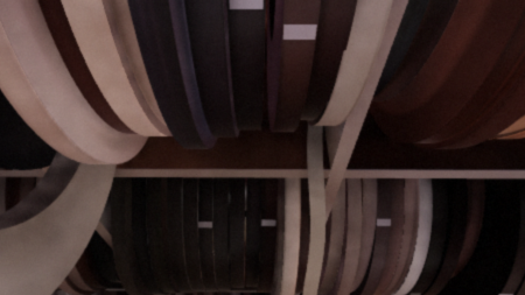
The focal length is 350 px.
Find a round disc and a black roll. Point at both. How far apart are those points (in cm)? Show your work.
Round disc: at (27, 58), depth ≈ 20.1 cm
Black roll: at (249, 26), depth ≈ 21.5 cm
Offset in the image plane ≈ 13.1 cm
Depth offset = 21.5 − 20.1 = 1.4 cm
Total distance = √(offset in the image plane² + depth offset²) = √(13.1² + 1.4²) = 13.2 cm
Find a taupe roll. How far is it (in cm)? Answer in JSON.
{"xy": [355, 201], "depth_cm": 54.1}
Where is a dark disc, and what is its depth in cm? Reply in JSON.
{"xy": [476, 196], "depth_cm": 58.6}
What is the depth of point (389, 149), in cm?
42.8
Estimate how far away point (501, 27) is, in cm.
21.7
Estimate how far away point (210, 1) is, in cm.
19.3
